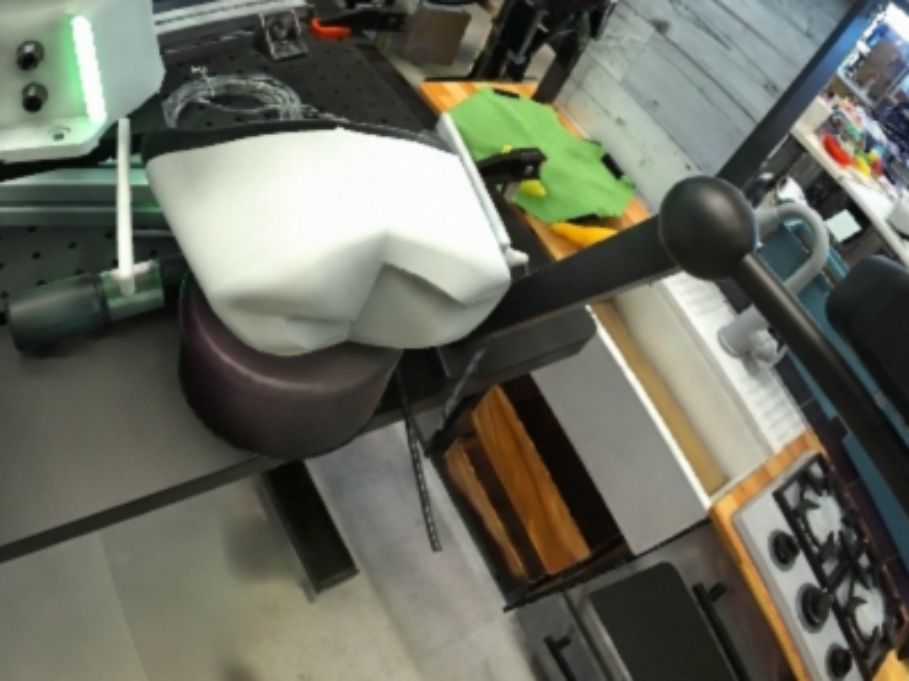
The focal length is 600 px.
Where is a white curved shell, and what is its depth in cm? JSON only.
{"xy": [424, 265], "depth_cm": 23.1}
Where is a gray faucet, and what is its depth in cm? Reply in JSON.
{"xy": [821, 249], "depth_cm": 56.9}
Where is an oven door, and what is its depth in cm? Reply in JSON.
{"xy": [645, 613], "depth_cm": 74.1}
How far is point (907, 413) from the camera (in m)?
0.13
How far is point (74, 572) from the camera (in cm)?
86.4
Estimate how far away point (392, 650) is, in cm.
96.0
